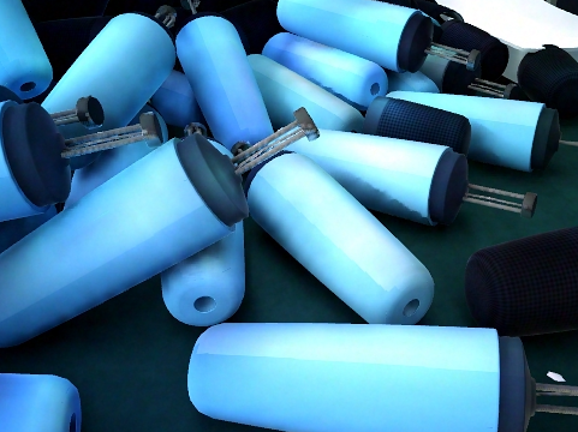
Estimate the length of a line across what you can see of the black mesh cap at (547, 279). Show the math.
Actual size ≈ 3.4 cm
Endpoints: (538, 234), (558, 332)
Size in the image = √((558 − 538)² + (332 − 234)²) = 100 px
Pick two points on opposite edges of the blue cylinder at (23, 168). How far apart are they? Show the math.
Actual size ≈ 3.6 cm
Endpoints: (10, 100), (33, 214)
Size in the image = √((33 − 10)² + (214 − 100)²) = 116 px
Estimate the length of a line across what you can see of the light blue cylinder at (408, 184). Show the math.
Actual size ≈ 3.4 cm
Endpoints: (403, 218), (415, 141)
Size in the image = √((415 − 403)² + (218 − 141)²) = 78 px
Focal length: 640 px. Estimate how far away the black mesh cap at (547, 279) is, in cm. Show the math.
Distance = focal length × actual size ÷ size in the image = 640 × 3.4 ÷ 100 = 21.8 cm
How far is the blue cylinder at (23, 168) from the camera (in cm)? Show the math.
Distance = focal length × actual size ÷ size in the image = 640 × 3.6 ÷ 116 = 19.9 cm
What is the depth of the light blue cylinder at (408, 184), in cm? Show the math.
Distance = focal length × actual size ÷ size in the image = 640 × 3.4 ÷ 78 = 27.9 cm
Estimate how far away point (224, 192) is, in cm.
19.5
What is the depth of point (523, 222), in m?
0.29
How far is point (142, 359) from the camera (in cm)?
21.3
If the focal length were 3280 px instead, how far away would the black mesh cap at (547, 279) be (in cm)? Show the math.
Distance = focal length × actual size ÷ size in the image = 3280 × 3.4 ÷ 100 = 111.5 cm
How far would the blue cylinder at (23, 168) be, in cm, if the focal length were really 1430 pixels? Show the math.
Distance = focal length × actual size ÷ size in the image = 1430 × 3.6 ÷ 116 = 44.4 cm
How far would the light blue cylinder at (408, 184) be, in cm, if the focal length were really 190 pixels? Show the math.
Distance = focal length × actual size ÷ size in the image = 190 × 3.4 ÷ 78 = 8.3 cm
